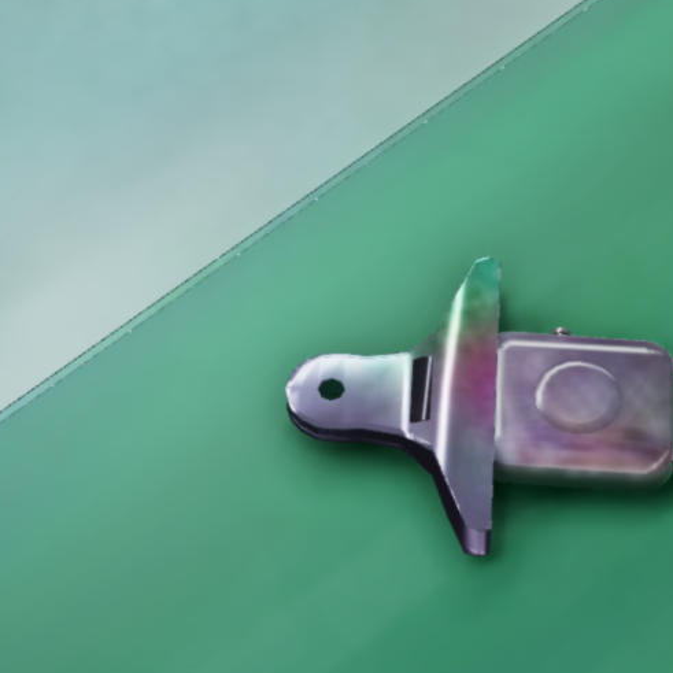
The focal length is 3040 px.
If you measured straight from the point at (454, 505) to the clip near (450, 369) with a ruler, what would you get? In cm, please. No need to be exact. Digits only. 3
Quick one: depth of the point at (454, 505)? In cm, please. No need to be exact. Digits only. 69
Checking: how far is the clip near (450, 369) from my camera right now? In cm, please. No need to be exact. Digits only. 69
